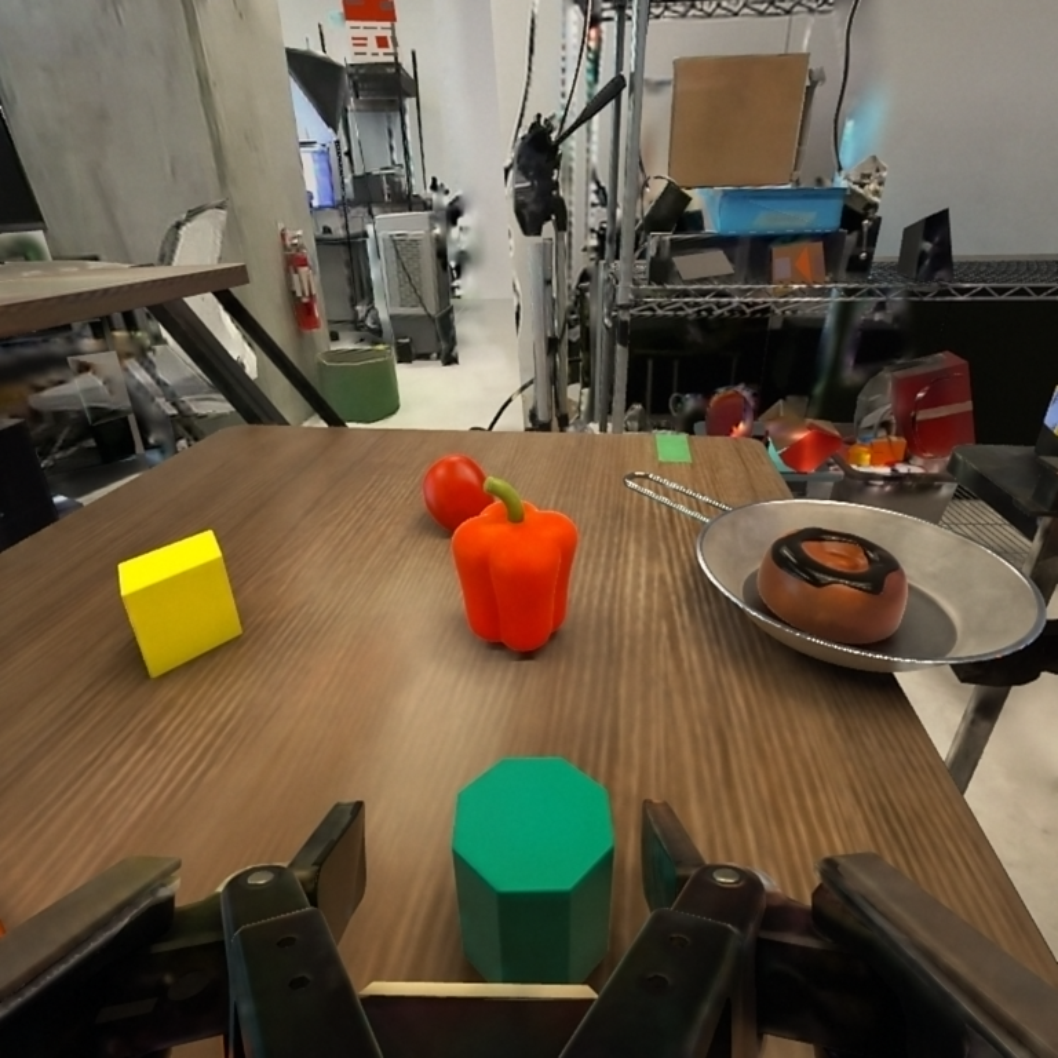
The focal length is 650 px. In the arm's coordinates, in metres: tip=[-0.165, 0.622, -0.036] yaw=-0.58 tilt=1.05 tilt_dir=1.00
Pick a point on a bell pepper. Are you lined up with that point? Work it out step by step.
Bell pepper: at (502, 602)
Spot straight below the gripper: (507, 903)
Error right in the image ≈ -0.004 m
Error up in the image ≈ 0.103 m
Image right, in the arm's axes = (cos(yaw), sin(yaw)) = (cos(-0.58), sin(-0.58)) = (0.836, -0.548)
Image up, in the arm's axes = (-sin(yaw), cos(yaw)) = (0.548, 0.836)
Move = error right × image right + error up × image up = -0.004 × (0.836, -0.548) + 0.103 × (0.548, 0.836) = (0.053, 0.088) m
Goal = tip + move = (-0.165, 0.622) + (0.053, 0.088) = (-0.112, 0.710) m
Length of the move = √(0.053² + 0.088²) = 0.103 m
Lined up (within 0.02 m)? 0.103 ≥ 0.02, so no
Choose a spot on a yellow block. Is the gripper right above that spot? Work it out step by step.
Yellow block: at (163, 602)
Spot straight below the gripper: (507, 903)
Error right in the image ≈ -0.139 m
Error up in the image ≈ 0.104 m
Image right, in the arm's axes = (cos(yaw), sin(yaw)) = (cos(-0.58), sin(-0.58)) = (0.836, -0.548)
Image up, in the arm's axes = (-sin(yaw), cos(yaw)) = (0.548, 0.836)
Move = error right × image right + error up × image up = -0.139 × (0.836, -0.548) + 0.104 × (0.548, 0.836) = (-0.059, 0.163) m
Goal = tip + move = (-0.165, 0.622) + (-0.059, 0.163) = (-0.224, 0.785) m
Length of the move = √((-0.059)² + 0.163²) = 0.173 m
Lined up (within 0.02 m)? 0.173 ≥ 0.02, so no
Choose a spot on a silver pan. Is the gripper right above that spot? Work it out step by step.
Silver pan: at (996, 602)
Spot straight below the gripper: (507, 903)
Error right in the image ≈ 0.203 m
Error up in the image ≈ 0.120 m
Image right, in the arm's axes = (cos(yaw), sin(yaw)) = (cos(-0.58), sin(-0.58)) = (0.836, -0.548)
Image up, in the arm's axes = (-sin(yaw), cos(yaw)) = (0.548, 0.836)
Move = error right × image right + error up × image up = 0.203 × (0.836, -0.548) + 0.120 × (0.548, 0.836) = (0.235, -0.011) m
Goal = tip + move = (-0.165, 0.622) + (0.235, -0.011) = (0.070, 0.611) m
Length of the move = √(0.235² + (-0.011)²) = 0.235 m
Lined up (within 0.02 m)? 0.235 ≥ 0.02, so no
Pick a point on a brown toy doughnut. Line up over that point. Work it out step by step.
Brown toy doughnut: at (854, 572)
Spot straight below the gripper: (507, 903)
Error right in the image ≈ 0.142 m
Error up in the image ≈ 0.121 m
Image right, in the arm's axes = (cos(yaw), sin(yaw)) = (cos(-0.58), sin(-0.58)) = (0.836, -0.548)
Image up, in the arm's axes = (-sin(yaw), cos(yaw)) = (0.548, 0.836)
Move = error right × image right + error up × image up = 0.142 × (0.836, -0.548) + 0.121 × (0.548, 0.836) = (0.185, 0.023) m
Goal = tip + move = (-0.165, 0.622) + (0.185, 0.023) = (0.020, 0.645) m
Length of the move = √(0.185² + 0.023²) = 0.186 m
Lined up before the move (within 0.02 m)? 0.186 ≥ 0.02, so no
